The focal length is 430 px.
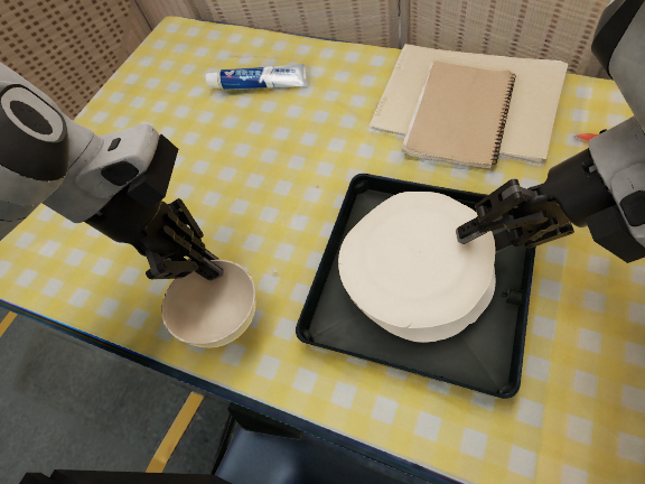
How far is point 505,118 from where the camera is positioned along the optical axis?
702 mm

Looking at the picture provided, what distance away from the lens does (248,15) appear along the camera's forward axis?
1.07 m

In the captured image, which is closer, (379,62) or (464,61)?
(464,61)

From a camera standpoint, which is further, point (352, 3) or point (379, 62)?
point (352, 3)

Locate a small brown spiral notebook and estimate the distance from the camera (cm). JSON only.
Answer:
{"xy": [454, 98], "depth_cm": 73.0}

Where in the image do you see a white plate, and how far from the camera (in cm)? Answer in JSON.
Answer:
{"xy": [414, 239], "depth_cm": 55.4}

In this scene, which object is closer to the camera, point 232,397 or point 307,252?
point 232,397

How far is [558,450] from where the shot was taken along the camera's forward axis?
1.526ft

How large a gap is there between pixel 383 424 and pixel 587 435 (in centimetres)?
23.4

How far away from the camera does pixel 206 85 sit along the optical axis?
34.71 inches

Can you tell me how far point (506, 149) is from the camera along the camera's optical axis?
26.44 inches

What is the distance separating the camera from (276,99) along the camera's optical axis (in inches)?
32.71

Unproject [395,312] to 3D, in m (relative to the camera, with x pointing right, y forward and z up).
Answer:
(0.090, 0.514, -0.085)

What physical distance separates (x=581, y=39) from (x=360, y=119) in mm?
461

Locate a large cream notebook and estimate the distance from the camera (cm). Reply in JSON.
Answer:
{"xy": [402, 87], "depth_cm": 77.7}

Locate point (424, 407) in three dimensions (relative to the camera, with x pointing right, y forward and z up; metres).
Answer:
(0.126, 0.515, -0.203)

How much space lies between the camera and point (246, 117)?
0.82 m

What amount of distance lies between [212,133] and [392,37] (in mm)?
599

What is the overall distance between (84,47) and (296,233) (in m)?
1.16

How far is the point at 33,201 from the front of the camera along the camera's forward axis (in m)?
0.36
